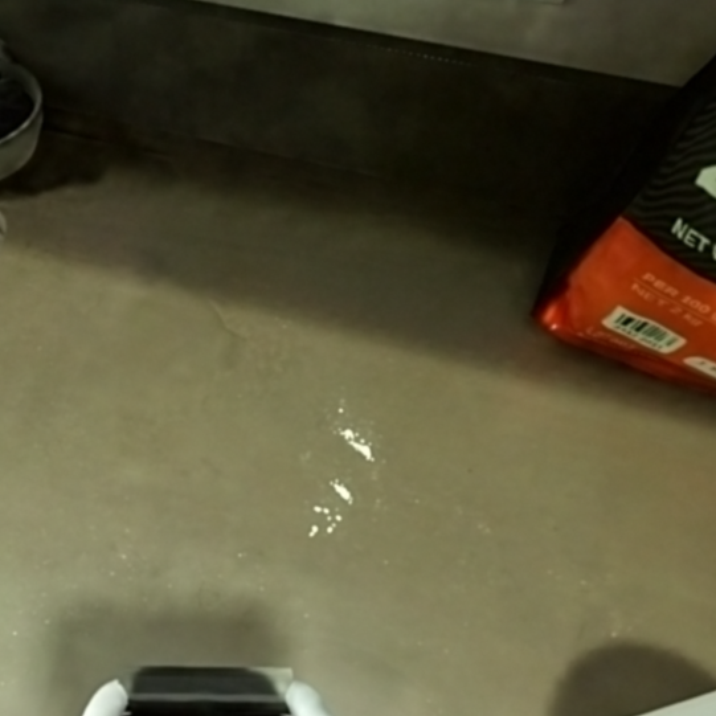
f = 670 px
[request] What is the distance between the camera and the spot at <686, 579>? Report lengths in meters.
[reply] 0.434 metres
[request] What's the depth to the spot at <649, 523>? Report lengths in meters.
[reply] 0.452 metres
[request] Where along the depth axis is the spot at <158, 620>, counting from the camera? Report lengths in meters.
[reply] 0.339 metres
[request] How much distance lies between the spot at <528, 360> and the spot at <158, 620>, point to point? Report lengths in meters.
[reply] 0.309 metres
